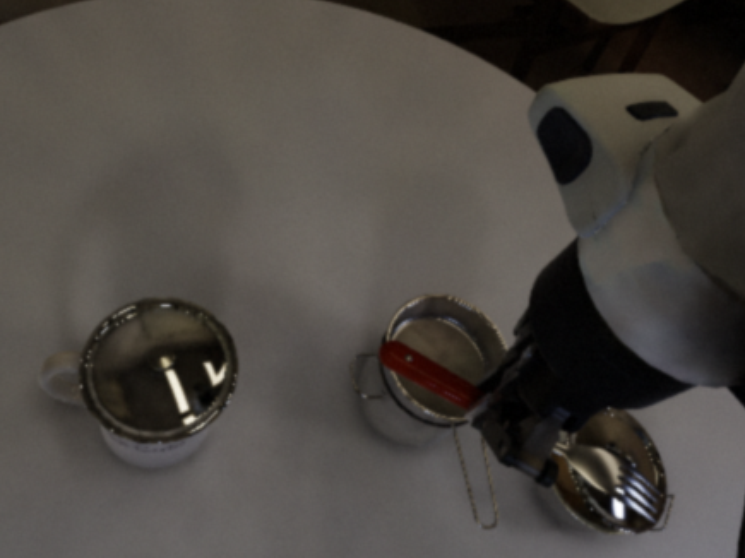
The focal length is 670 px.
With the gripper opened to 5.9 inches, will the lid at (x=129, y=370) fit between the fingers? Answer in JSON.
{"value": true}
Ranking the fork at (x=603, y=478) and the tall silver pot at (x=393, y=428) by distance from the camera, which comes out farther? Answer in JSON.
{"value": "tall silver pot"}
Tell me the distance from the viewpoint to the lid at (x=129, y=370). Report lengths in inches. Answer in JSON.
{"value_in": 16.3}
